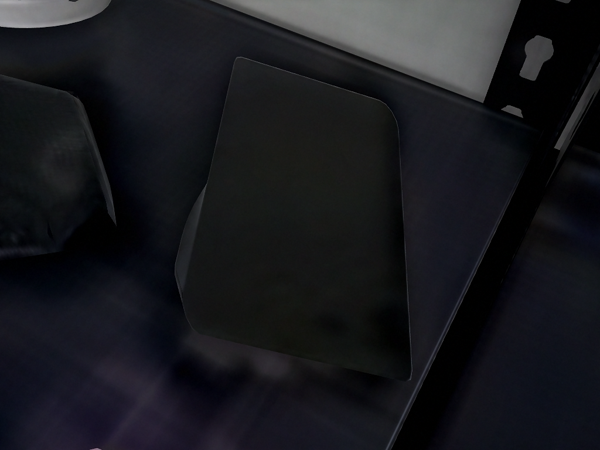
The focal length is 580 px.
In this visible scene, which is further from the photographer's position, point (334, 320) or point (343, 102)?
point (343, 102)

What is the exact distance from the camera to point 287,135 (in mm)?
247

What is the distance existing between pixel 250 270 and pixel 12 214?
8.7 cm

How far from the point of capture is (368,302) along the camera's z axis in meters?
0.199

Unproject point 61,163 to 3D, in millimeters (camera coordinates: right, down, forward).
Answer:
(-91, -24, 221)

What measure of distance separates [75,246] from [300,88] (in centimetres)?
12.2

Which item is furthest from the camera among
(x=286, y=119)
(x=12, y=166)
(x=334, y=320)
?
(x=286, y=119)

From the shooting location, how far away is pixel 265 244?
0.212 metres

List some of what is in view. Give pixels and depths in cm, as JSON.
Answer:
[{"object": "dark rectangular block", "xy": [272, 199], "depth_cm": 22.5}]

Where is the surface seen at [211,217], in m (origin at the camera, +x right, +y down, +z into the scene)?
(-0.034, -0.003, 0.219)

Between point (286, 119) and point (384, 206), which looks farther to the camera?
point (286, 119)

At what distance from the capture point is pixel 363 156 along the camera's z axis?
24.1cm

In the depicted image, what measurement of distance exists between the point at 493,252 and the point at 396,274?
5.4 cm

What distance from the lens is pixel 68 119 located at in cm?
23.5

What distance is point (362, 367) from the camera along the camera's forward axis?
0.607ft

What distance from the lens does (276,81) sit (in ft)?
0.879

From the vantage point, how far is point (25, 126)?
0.232 metres
